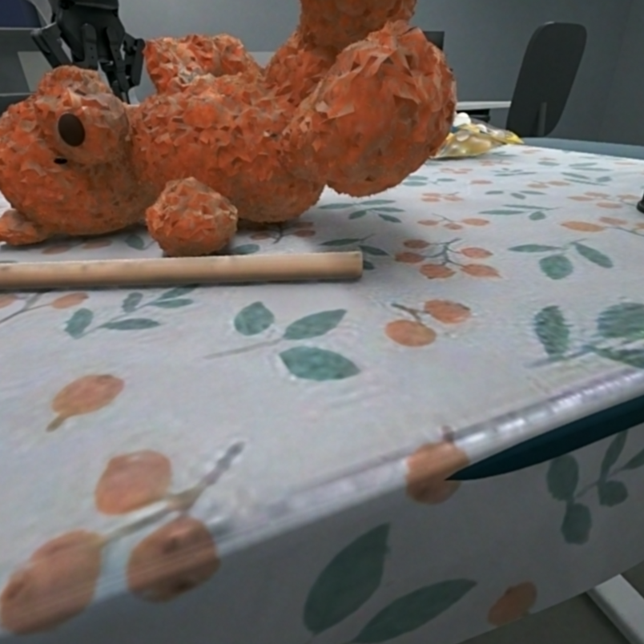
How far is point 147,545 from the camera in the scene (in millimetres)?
105

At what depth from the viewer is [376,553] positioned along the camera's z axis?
0.13m

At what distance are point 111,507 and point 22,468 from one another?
37 mm

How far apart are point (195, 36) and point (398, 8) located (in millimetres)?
169

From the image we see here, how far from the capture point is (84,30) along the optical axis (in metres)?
0.45

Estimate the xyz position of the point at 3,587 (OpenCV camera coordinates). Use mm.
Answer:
(-75, 62, 98)

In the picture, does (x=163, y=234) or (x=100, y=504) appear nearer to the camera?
(x=100, y=504)

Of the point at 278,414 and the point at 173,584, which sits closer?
the point at 173,584

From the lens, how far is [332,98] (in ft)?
0.59

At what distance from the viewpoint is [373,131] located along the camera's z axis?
17.9cm

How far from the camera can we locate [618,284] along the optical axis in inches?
8.62

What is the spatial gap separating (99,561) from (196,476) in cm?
3.0

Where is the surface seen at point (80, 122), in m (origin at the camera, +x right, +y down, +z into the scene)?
(-0.159, -0.131, 0.258)

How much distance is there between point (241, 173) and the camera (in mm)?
286

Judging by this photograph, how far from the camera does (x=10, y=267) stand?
241mm

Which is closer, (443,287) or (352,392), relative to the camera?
(352,392)

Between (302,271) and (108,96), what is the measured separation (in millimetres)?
185
